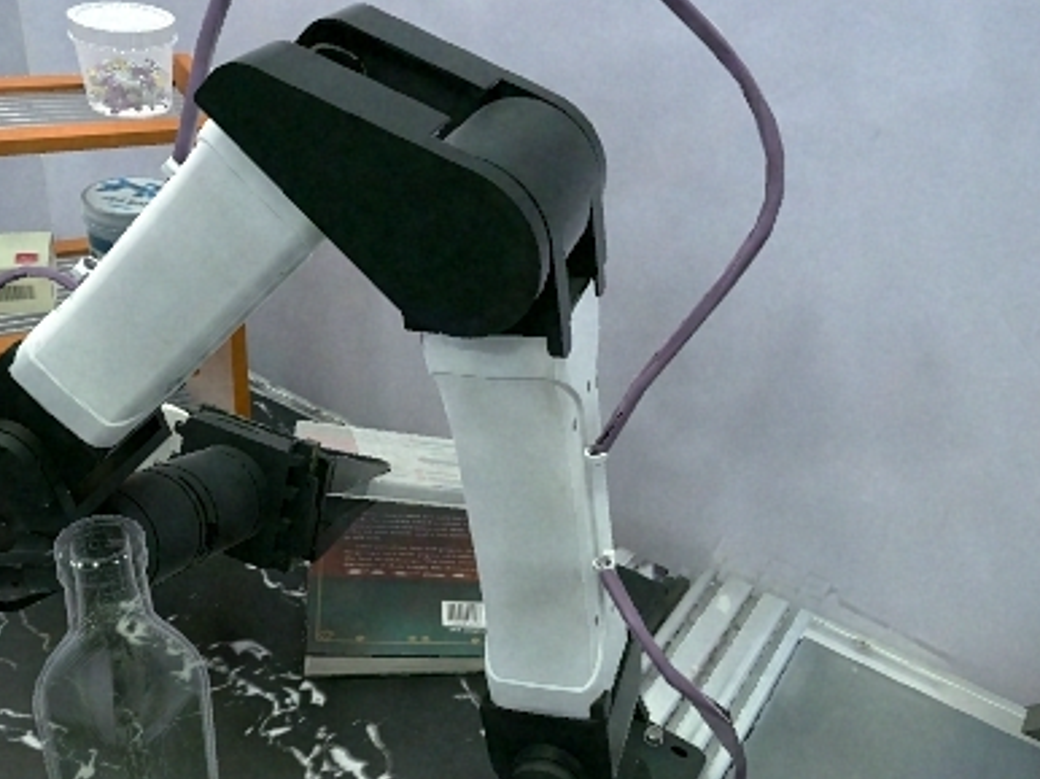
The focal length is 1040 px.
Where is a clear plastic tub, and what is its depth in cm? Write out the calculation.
Pixel: (149, 82)
Edge pixels: (122, 118), (124, 51)
Size in the image = √((124 - 122)² + (118 - 51)²) = 67 px
Real size ≈ 4.1 cm
Depth = focal length · real size / size in the image = 1040 · 4.1 / 67 = 63.6 cm
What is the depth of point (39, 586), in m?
0.509
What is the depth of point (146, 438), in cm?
51.8
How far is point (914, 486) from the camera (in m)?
0.699
